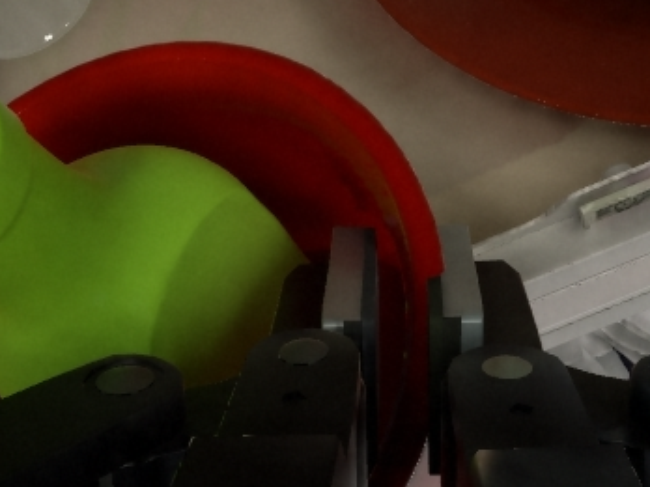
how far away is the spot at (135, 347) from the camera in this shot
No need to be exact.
~5 inches
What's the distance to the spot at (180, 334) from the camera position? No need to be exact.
~5 inches
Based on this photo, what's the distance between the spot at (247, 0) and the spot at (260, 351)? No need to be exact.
~11 inches
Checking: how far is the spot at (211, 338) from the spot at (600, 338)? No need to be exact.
~15 inches
